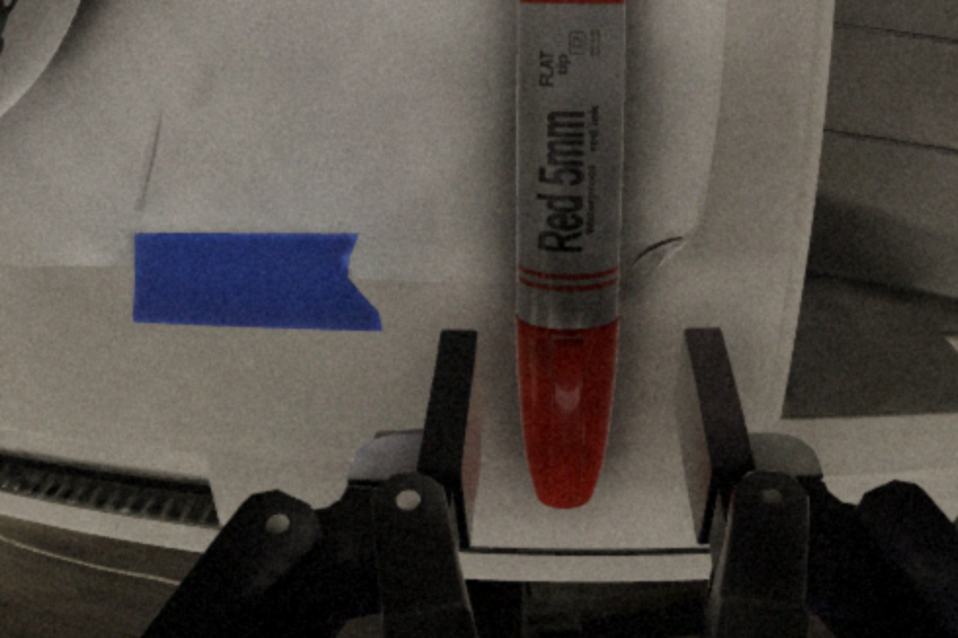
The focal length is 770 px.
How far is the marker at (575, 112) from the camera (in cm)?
15.1
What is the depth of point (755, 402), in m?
0.186
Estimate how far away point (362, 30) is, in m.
0.154
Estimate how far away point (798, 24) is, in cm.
15.4
